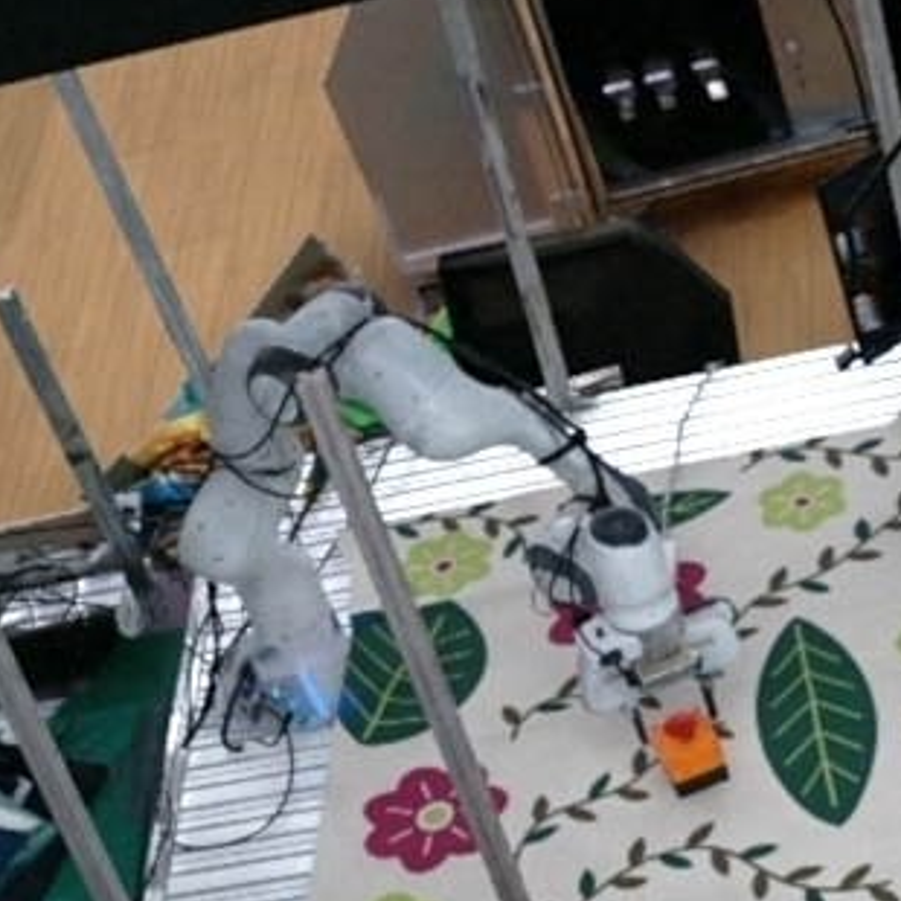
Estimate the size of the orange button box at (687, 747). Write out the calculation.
Physical size ~ 10.4 cm
Endpoints: (674, 714), (704, 790)
Size in the image = sqrt((704 - 674)**2 + (790 - 714)**2) = 82 px
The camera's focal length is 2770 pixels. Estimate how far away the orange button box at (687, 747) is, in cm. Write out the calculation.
Depth = focal length * physical size / size in the image = 2770 * 10.4 / 82 = 351.3 cm
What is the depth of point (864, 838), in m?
3.33
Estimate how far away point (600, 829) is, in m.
3.48
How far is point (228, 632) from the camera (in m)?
4.00
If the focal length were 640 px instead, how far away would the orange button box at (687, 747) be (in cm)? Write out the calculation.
Depth = focal length * physical size / size in the image = 640 * 10.4 / 82 = 81.2 cm
